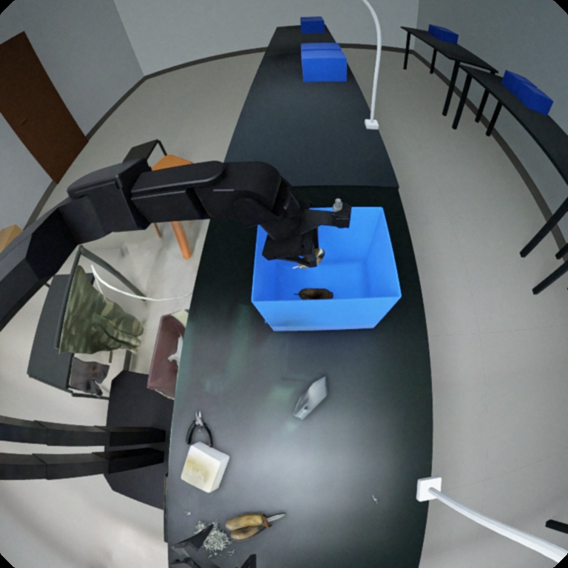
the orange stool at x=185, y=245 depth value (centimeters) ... 154.7
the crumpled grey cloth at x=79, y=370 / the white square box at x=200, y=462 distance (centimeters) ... 80.7
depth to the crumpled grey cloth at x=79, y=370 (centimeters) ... 86.8
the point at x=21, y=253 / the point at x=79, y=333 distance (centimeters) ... 70.8
